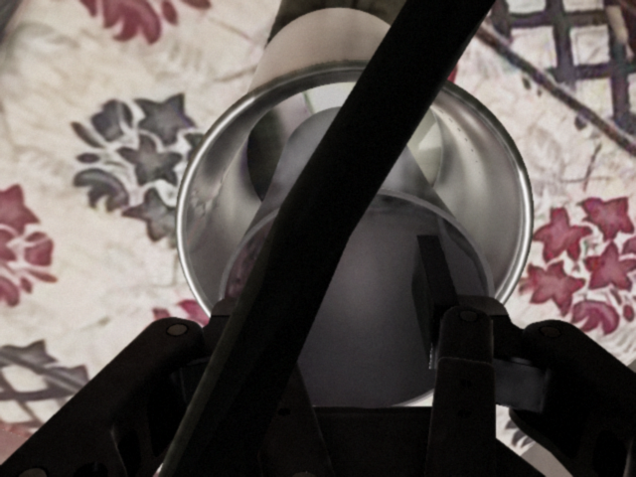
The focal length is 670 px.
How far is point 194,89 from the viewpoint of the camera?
0.380 metres

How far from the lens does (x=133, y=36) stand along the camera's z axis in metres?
0.366

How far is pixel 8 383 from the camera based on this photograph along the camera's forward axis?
0.479m

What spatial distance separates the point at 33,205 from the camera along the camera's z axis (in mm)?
413

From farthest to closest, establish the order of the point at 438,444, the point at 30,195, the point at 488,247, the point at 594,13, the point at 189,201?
1. the point at 30,195
2. the point at 594,13
3. the point at 488,247
4. the point at 189,201
5. the point at 438,444

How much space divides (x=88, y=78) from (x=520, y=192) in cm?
26.2

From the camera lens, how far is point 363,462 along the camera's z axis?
4.89 inches

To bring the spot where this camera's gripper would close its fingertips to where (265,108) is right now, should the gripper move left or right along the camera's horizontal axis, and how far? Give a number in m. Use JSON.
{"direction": "left", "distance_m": 0.028}

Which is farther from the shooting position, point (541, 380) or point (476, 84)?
point (476, 84)

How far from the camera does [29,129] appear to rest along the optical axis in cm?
39.0

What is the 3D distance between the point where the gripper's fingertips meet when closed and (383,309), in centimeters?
3.7

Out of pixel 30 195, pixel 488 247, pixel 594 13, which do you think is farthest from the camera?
pixel 30 195

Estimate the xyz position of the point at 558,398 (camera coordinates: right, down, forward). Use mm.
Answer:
(57, 38, 159)

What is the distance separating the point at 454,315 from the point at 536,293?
0.307 meters

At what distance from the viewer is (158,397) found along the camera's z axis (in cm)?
16.5

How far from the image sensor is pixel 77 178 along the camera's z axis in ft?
1.328

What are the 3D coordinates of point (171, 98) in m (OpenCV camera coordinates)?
(-0.083, -0.079, 0.383)

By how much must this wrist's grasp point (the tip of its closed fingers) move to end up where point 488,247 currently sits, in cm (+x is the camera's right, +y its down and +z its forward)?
(5.0, -0.5, 3.4)

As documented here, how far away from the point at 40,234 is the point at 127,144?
0.282 ft

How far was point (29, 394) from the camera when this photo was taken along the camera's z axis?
1.586ft

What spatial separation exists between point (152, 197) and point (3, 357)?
16.9cm

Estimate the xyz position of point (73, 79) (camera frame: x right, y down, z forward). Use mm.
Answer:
(-137, -89, 377)

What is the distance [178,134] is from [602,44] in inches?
9.57

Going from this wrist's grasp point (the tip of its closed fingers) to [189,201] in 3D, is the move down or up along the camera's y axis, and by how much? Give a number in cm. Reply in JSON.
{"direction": "up", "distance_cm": 2.0}

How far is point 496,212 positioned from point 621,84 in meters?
0.198

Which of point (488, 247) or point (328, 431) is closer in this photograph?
point (328, 431)
